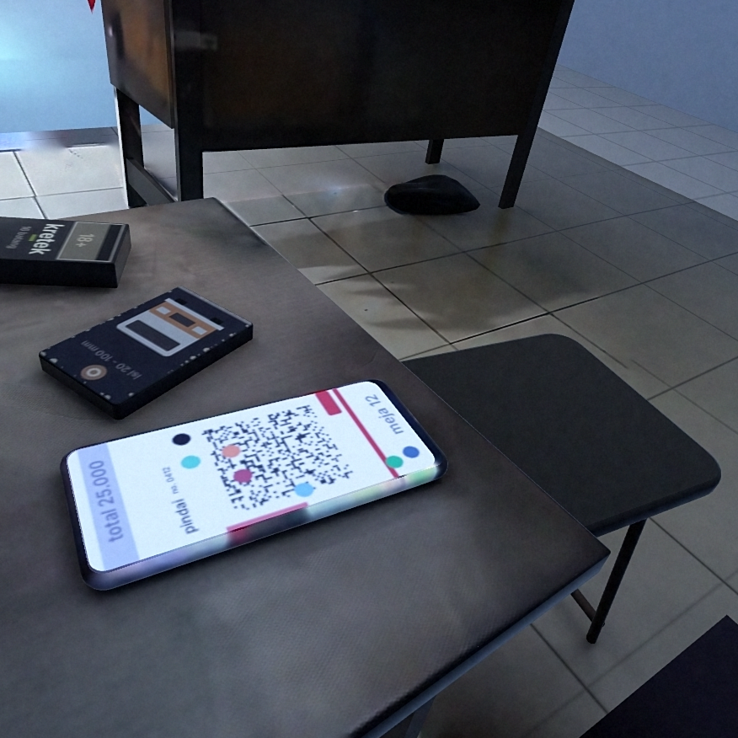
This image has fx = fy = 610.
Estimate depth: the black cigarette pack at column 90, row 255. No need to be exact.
Approximately 0.36 metres.
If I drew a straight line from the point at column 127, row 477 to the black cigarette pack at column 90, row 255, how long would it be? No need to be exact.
It's about 0.18 metres.
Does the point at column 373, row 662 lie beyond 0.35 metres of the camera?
No.
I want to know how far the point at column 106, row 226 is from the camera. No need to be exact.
I'd estimate 0.39 metres.
